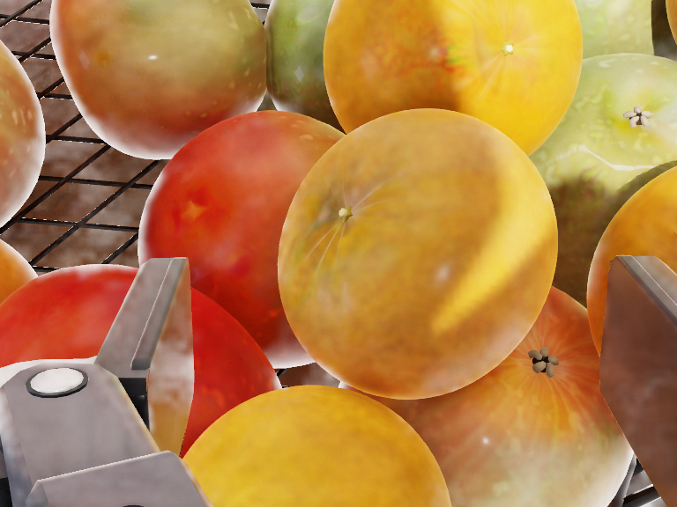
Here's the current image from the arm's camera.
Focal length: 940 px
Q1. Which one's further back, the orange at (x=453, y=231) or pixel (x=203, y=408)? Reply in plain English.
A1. Pixel (x=203, y=408) is further away.

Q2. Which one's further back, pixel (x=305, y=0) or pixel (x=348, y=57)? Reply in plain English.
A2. Pixel (x=305, y=0) is further away.

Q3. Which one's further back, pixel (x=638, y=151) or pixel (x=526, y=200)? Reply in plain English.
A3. Pixel (x=638, y=151) is further away.

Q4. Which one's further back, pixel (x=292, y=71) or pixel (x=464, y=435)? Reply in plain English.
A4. Pixel (x=292, y=71) is further away.

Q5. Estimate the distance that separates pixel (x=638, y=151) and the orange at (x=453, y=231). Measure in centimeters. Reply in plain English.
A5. 7.3 cm or so.

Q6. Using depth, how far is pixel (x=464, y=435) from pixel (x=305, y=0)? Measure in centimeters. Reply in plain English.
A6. The distance is about 12.0 cm.

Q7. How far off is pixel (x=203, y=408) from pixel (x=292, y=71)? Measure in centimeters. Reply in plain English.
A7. Looks like 10.0 cm.

